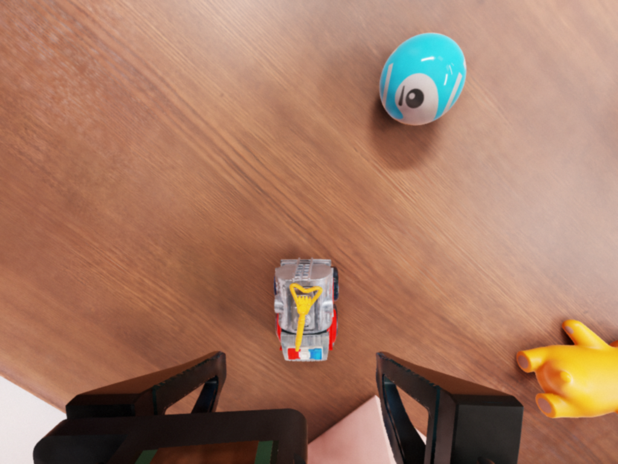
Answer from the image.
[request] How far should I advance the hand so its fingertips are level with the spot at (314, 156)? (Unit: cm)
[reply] approx. 10.4 centimetres
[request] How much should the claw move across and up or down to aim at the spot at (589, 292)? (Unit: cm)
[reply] 29.2 centimetres right, then 0.0 centimetres up
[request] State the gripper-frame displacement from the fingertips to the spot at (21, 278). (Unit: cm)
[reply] 31.1 centimetres left, then 0.9 centimetres up, then 13.7 centimetres forward
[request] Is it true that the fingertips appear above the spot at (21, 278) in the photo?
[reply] no
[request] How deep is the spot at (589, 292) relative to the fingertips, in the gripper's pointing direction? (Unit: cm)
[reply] approx. 11.7 centimetres
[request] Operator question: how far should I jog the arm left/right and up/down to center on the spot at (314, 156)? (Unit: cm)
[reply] 1.0 centimetres right, then 13.4 centimetres up
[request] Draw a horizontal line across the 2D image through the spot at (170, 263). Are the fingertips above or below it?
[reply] below
